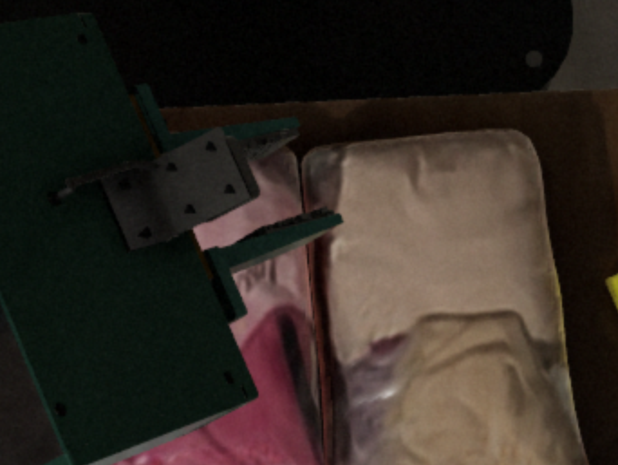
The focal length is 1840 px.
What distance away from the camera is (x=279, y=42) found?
132.2 centimetres

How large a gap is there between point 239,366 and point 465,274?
0.28 meters

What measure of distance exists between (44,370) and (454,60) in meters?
0.78

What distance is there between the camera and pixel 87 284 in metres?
0.60

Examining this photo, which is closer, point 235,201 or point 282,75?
point 235,201

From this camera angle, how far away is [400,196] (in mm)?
906

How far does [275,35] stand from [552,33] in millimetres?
200

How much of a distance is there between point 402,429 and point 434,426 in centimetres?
1.6

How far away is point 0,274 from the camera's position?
583 mm

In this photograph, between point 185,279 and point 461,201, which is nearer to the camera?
point 185,279

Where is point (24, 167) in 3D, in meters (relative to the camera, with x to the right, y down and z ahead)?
(-0.094, -0.021, 0.607)

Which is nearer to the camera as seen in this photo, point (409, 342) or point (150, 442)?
point (150, 442)

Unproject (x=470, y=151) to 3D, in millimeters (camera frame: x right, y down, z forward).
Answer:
(80, -40, 907)

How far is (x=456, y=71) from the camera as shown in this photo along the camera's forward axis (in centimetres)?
131.8

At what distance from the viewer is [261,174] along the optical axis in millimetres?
919

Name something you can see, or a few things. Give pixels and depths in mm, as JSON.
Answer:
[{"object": "beige bagged garment", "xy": [463, 371], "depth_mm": 891}]

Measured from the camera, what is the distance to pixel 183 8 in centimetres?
132.7

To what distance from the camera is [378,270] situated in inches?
35.60
